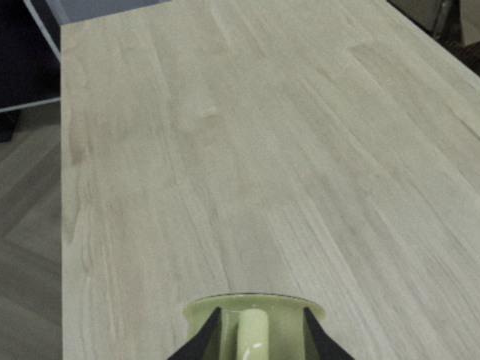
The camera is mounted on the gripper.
Query: Depth reading at point (300, 167)? Round it.
Result: I'd say 39cm.
Query: how far is point (114, 293) in front of gripper along the direction its pointing
Round it.
Result: That'd be 12cm.
Query: Advance the TCP 20cm along its approach direction: would it remain short of point (334, 338)?
Result: no
